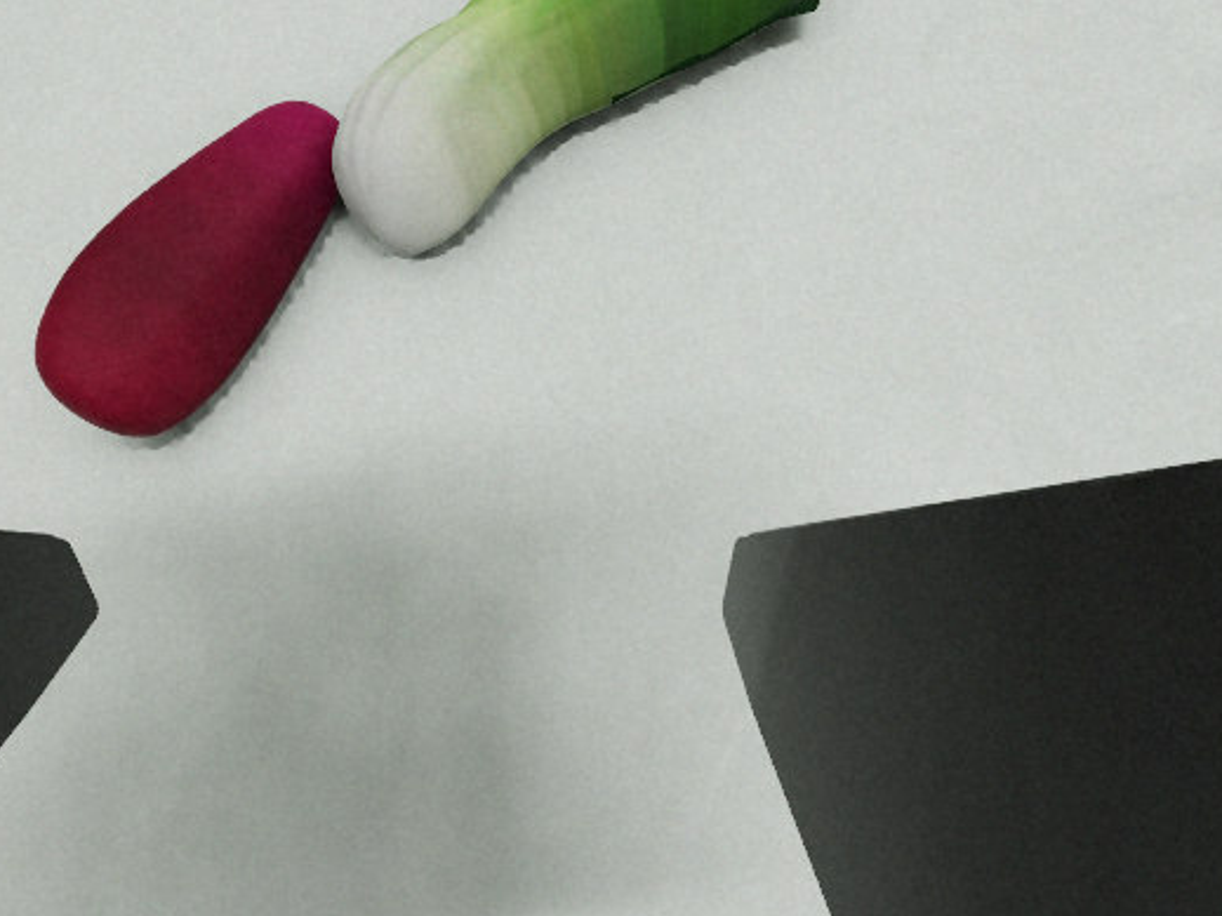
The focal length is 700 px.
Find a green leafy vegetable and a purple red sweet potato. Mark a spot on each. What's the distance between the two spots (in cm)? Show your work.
Green leafy vegetable: pixel (521, 71), depth ≈ 18.5 cm
Purple red sweet potato: pixel (203, 246), depth ≈ 18.1 cm
Offset across the image ≈ 9.5 cm
Depth offset = 18.5 - 18.1 = 0.4 cm
Total distance = √(offset across the image² + depth offset²) = √(9.5² + 0.4²) = 9.5 cm
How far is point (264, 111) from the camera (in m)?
0.20
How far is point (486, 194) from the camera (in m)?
0.20
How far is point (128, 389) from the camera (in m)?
0.17
